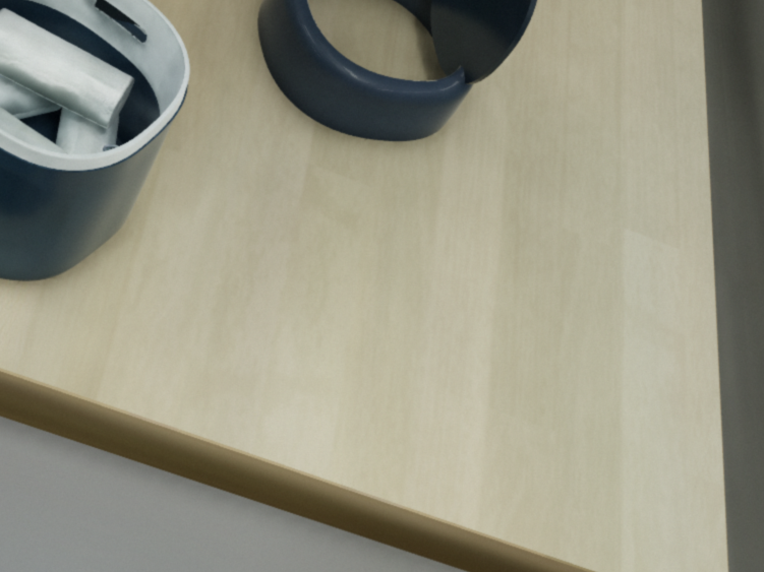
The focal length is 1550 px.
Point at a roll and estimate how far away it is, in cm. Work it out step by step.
Pixel: (92, 80)
Edge pixels: (40, 95), (68, 42)
Span in pixels = sqrt((68 - 40)^2 + (95 - 42)^2) = 60 px
Real span: about 3.2 cm
Distance = focal length * real span / span in pixels = 1550 * 3.2 / 60 = 82.7 cm
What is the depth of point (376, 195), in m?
0.928
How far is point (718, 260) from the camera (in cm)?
232.0
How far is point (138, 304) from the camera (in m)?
0.818
